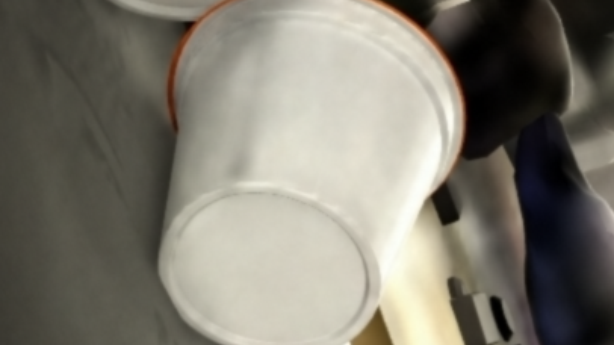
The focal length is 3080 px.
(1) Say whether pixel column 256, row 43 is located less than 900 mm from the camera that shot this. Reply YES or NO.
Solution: YES.
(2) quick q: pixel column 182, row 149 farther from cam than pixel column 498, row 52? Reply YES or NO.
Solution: NO.
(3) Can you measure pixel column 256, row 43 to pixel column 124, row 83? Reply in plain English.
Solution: Pixel column 124, row 83 lies at a distance from pixel column 256, row 43 of about 24 mm.
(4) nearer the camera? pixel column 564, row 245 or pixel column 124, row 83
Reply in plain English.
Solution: Weighing pixel column 564, row 245 against pixel column 124, row 83 for camera distance, the nearer is pixel column 124, row 83.
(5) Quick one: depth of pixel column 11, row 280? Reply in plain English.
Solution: Pixel column 11, row 280 sits 414 mm from the camera.
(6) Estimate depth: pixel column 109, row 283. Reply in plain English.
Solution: The distance between the lens and pixel column 109, row 283 is 455 mm.
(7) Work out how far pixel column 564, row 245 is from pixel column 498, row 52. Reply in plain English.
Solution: From pixel column 564, row 245 to pixel column 498, row 52 it is 92 mm.
